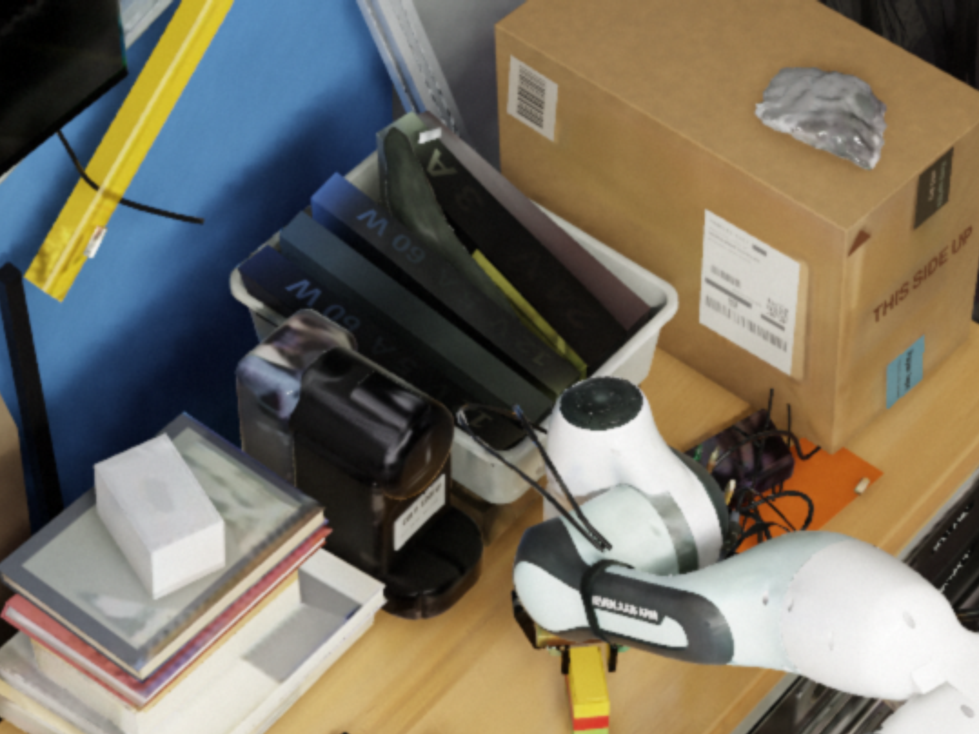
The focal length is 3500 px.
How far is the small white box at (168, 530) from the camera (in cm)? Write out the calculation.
Actual size ≈ 12.8 cm
Endpoints: (119, 454), (199, 577)
Apparent size = √((199 - 119)² + (577 - 454)²) = 147 px
Depth = focal length × actual size / apparent size = 3500 × 12.8 / 147 = 304.8 cm
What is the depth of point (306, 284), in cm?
326.0
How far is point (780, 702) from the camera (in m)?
3.273
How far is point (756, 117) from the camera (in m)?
3.239
